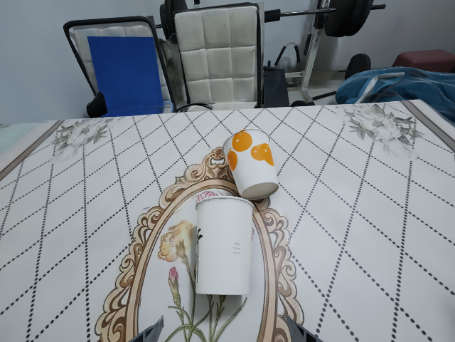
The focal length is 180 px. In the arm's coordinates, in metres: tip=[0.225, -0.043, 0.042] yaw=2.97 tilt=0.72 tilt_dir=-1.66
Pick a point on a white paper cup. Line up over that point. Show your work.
White paper cup: at (222, 217)
Where the gripper would land: (231, 312)
Gap right in the picture ≈ -0.005 m
Gap up in the picture ≈ 0.075 m
Picture right, in the arm's axes = (cos(yaw), sin(yaw)) = (cos(2.97), sin(2.97)) = (-0.985, 0.171)
Picture up, in the arm's axes = (-sin(yaw), cos(yaw)) = (-0.171, -0.985)
Move = gap right * picture right + gap up * picture up = -0.005 * (-0.985, 0.171) + 0.075 * (-0.171, -0.985) = (-0.008, -0.075) m
Target = tip + move = (0.225, -0.043) + (-0.008, -0.075) = (0.217, -0.118) m
Distance to move = sqrt((-0.008)^2 + (-0.075)^2) = 0.075 m
Lined up already (within 0.02 m)? 0.075 >= 0.02, so no
